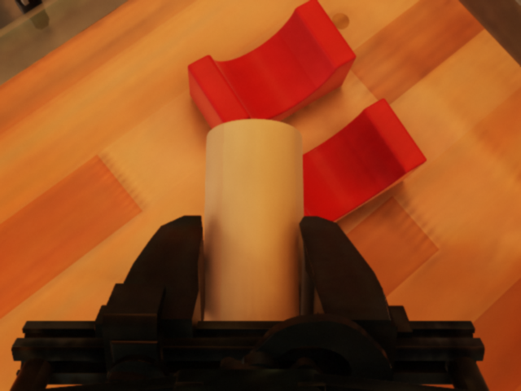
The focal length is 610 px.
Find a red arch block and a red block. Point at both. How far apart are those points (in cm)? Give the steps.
Red arch block: pixel (334, 185), depth: about 24.4 cm
Red block: pixel (278, 63), depth: about 25.3 cm
Difference in the image plane: about 5.5 cm
Depth difference = 25.3 - 24.4 = 0.9 cm
Straight-line distance = sqrt(difference in the image plane^2 + depth difference^2) = sqrt(5.5^2 + 0.9^2) = 5.6 cm
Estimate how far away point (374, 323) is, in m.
0.12
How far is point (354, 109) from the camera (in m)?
0.26
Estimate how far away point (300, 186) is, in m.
0.18
